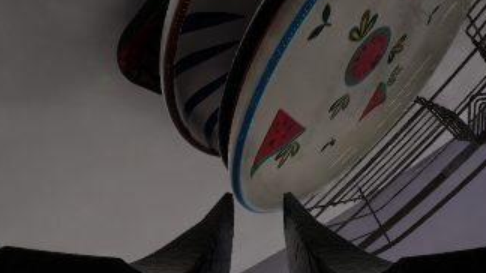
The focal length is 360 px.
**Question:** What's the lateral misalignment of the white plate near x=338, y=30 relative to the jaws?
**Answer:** 3.5 cm right

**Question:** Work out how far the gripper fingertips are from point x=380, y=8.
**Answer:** 10.0 cm

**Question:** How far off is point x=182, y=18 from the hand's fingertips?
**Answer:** 7.0 cm

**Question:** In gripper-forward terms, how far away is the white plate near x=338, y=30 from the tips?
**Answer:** 4.9 cm

